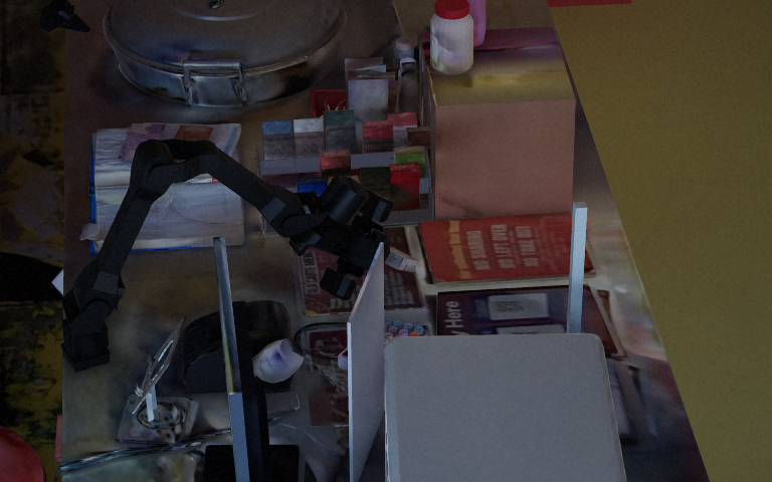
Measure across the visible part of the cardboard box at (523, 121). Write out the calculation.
Physical size ≈ 26.0 cm
Edge pixels: (429, 126), (574, 119)
Size in the image = √((574 − 429)² + (126 − 119)²) = 145 px
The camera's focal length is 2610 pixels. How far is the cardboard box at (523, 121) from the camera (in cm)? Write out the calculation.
Distance from the camera = focal length × physical size / size in the image = 2610 × 26.0 / 145 = 468.0 cm
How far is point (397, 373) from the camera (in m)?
3.614
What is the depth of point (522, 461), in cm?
343.8
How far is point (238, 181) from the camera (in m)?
4.241
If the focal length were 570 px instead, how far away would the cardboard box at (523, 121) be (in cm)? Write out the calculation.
Distance from the camera = focal length × physical size / size in the image = 570 × 26.0 / 145 = 102.2 cm
